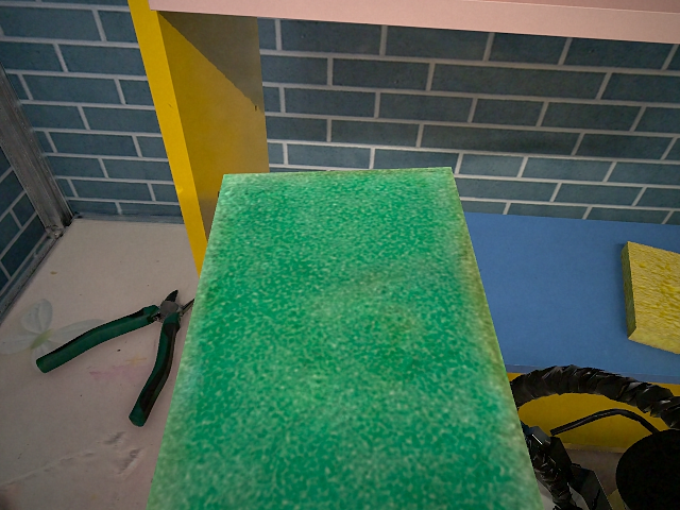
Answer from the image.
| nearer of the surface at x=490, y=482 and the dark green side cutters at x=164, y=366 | surface at x=490, y=482 |
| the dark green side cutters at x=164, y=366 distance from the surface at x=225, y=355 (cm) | 44.7 |
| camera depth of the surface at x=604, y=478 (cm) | 44.8 |
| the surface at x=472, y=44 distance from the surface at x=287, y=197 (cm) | 50.0 |
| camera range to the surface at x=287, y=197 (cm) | 13.2 |
